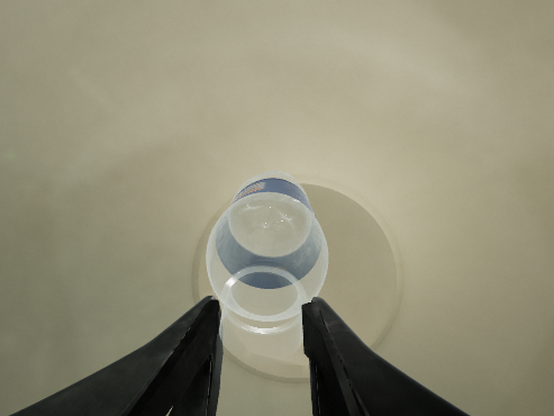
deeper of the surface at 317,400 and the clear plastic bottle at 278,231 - the clear plastic bottle at 278,231
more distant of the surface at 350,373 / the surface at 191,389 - the surface at 191,389
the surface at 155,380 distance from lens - 1.4 inches
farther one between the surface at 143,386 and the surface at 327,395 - the surface at 327,395
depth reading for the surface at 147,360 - 1.7 inches
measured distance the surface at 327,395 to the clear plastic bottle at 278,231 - 2.4 inches
